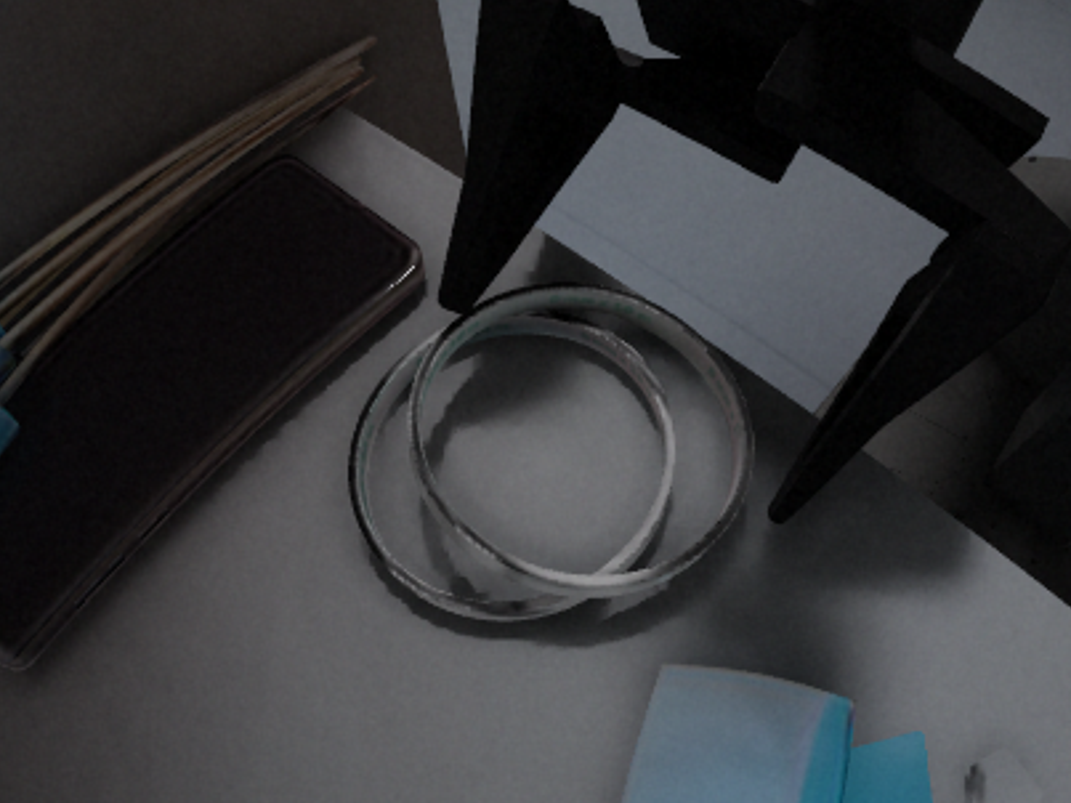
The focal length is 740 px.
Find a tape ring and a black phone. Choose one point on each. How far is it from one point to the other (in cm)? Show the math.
Tape ring: at (639, 315), depth: about 19.8 cm
Black phone: at (211, 288), depth: about 20.5 cm
Offset across the image: about 12.9 cm
Depth offset = 20.5 - 19.8 = 0.7 cm
Straight-line distance = sqrt(offset across the image^2 + depth offset^2) = sqrt(12.9^2 + 0.7^2) = 12.9 cm
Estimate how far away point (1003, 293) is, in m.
0.125
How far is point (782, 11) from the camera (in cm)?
14.0
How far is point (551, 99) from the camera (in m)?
0.180
